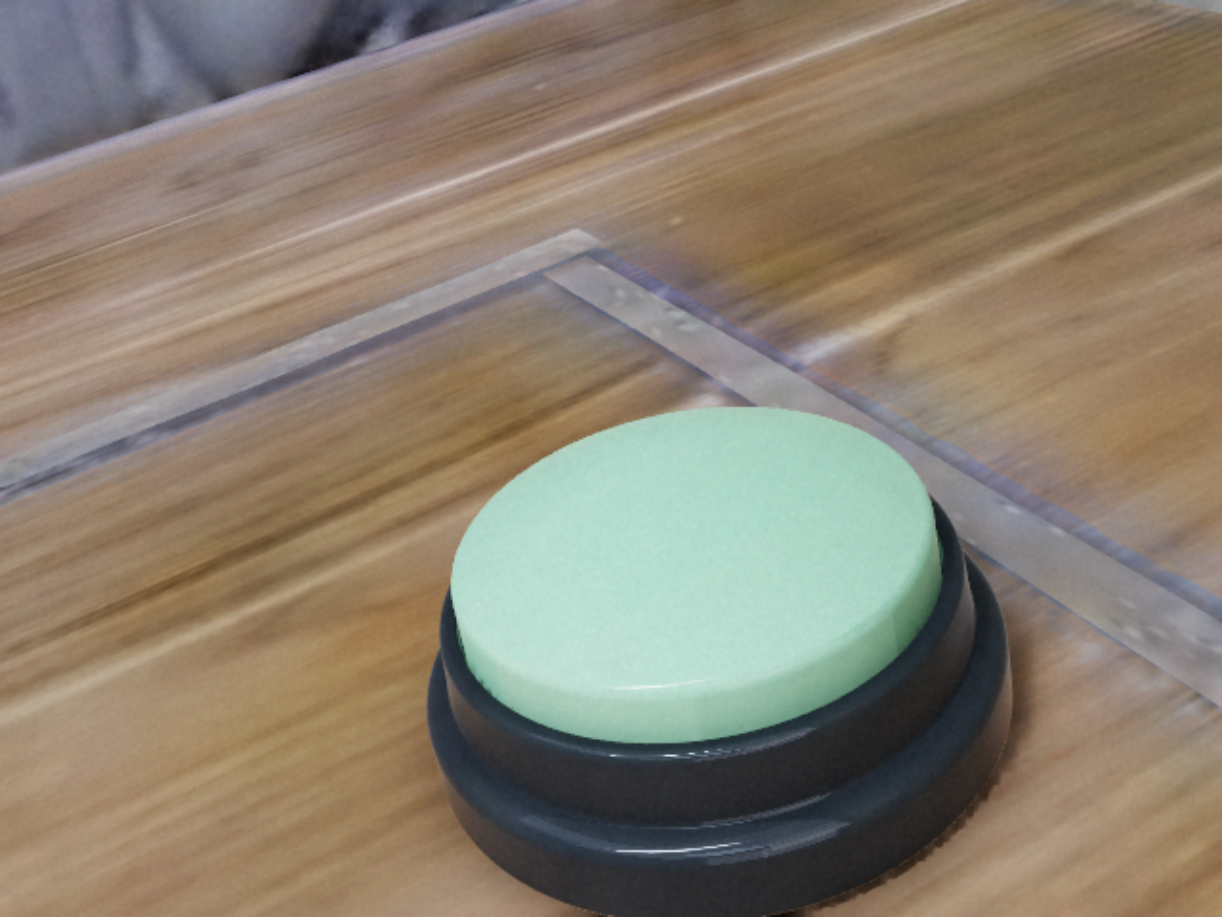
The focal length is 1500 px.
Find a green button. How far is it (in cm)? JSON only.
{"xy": [634, 663], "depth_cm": 18.9}
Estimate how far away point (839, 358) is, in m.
0.32
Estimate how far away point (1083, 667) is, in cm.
22.5
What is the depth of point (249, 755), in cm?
24.3
